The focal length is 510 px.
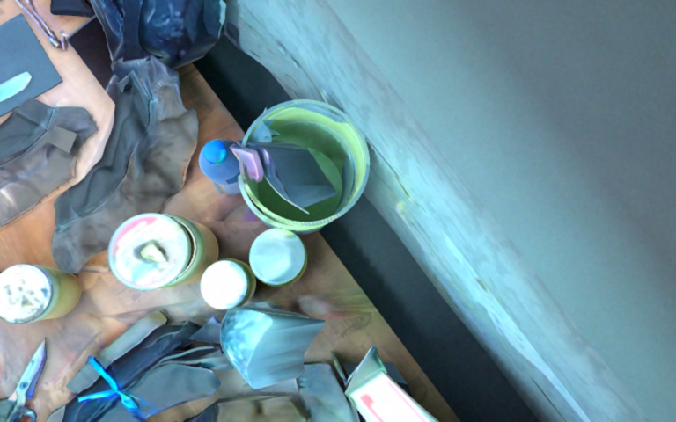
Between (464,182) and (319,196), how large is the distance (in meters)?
0.22

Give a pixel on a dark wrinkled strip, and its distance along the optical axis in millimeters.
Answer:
(124, 190), 827 millimeters

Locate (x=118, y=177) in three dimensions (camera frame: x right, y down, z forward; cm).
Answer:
(-35.4, -5.5, 82.7)

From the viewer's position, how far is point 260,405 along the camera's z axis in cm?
75.5

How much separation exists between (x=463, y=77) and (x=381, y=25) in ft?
0.34

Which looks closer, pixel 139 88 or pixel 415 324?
pixel 139 88

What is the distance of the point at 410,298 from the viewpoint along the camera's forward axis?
95.1cm

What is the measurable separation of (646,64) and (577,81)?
47 millimetres

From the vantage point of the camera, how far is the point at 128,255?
66.9cm

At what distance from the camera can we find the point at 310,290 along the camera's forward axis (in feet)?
2.74

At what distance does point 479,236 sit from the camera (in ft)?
1.88

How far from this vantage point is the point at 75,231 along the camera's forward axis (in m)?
0.80

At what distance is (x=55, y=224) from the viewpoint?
0.83 m

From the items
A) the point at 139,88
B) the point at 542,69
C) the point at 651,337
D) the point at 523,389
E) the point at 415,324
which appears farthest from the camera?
the point at 415,324

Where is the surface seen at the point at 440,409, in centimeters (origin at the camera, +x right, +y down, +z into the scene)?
(16.5, 31.9, 82.3)

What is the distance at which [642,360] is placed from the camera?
42.7cm

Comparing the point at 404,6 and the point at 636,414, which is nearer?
the point at 404,6

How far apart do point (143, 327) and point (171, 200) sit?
0.21 meters
